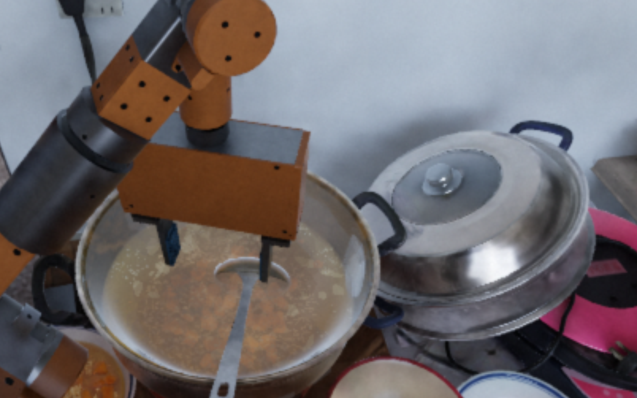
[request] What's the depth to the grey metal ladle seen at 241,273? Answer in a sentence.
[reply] The range from the camera to the grey metal ladle seen at 241,273 is 694 millimetres.
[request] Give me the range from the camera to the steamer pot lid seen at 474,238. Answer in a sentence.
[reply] The photo places the steamer pot lid seen at 474,238 at a depth of 756 millimetres.
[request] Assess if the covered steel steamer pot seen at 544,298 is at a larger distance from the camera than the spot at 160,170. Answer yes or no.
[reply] Yes
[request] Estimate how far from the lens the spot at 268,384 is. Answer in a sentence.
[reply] The spot at 268,384 lies at roughly 558 millimetres from the camera.
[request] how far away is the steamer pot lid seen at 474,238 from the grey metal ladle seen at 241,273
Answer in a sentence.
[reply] Measured in 3D, the distance from the grey metal ladle seen at 241,273 to the steamer pot lid seen at 474,238 is 306 millimetres.
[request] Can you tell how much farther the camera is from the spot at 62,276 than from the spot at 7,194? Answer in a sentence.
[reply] The spot at 62,276 is more remote from the camera than the spot at 7,194 by 506 millimetres.
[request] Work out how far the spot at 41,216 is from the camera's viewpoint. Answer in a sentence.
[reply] The photo places the spot at 41,216 at a depth of 347 millimetres.
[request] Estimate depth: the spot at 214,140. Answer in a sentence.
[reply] The z-distance from the camera to the spot at 214,140 is 427 millimetres.
